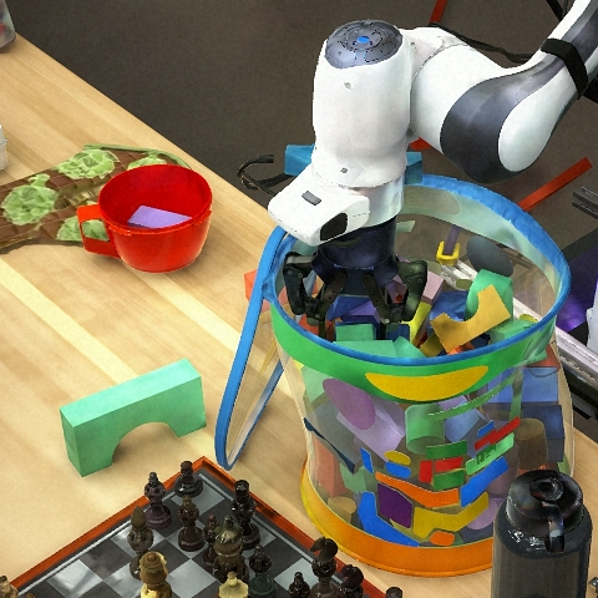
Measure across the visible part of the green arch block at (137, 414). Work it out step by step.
True size ~ 15.6 cm
Edges: (66, 444), (201, 388)
Apparent size = sqrt((201 - 66)**2 + (444 - 388)**2) = 146 px
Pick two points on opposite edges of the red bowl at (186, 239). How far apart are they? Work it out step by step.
True size ~ 16.0 cm
Edges: (77, 218), (210, 218)
Apparent size = 210 - 77 = 133 px
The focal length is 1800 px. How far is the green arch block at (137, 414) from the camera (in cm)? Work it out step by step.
Depth = focal length * true size / apparent size = 1800 * 15.6 / 146 = 192.3 cm
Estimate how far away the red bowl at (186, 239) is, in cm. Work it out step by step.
Depth = focal length * true size / apparent size = 1800 * 16.0 / 133 = 216.5 cm
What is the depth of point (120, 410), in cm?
190.3
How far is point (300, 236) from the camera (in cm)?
163.0
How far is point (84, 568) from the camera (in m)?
1.798
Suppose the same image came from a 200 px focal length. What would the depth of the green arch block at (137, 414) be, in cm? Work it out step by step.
Depth = focal length * true size / apparent size = 200 * 15.6 / 146 = 21.4 cm
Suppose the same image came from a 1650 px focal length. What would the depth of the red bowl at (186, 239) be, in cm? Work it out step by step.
Depth = focal length * true size / apparent size = 1650 * 16.0 / 133 = 198.5 cm
